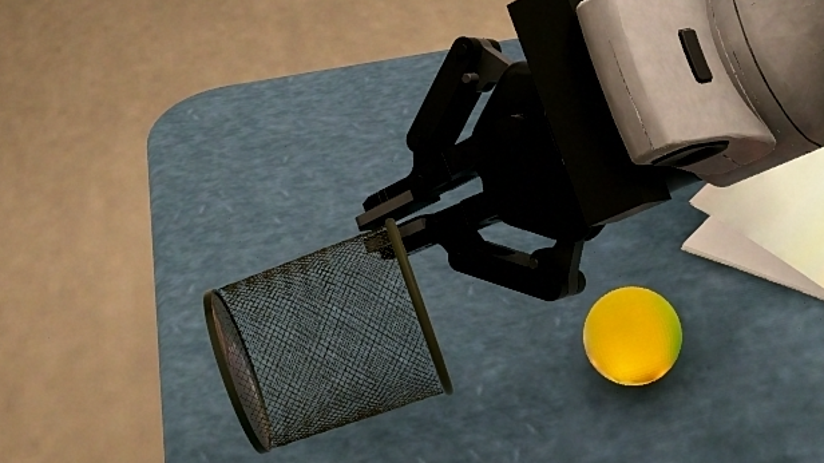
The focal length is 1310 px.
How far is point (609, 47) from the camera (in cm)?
46.4
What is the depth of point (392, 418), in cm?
68.6
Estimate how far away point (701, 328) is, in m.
0.72
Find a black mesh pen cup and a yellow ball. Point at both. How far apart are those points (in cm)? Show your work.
Black mesh pen cup: pixel (250, 414), depth: about 60.1 cm
Yellow ball: pixel (649, 331), depth: about 66.1 cm
Gap in the image plane: about 19.3 cm
Depth gap = 66.1 - 60.1 = 6.0 cm
Total distance = sqrt(gap in the image plane^2 + depth gap^2) = sqrt(19.3^2 + 6.0^2) = 20.2 cm
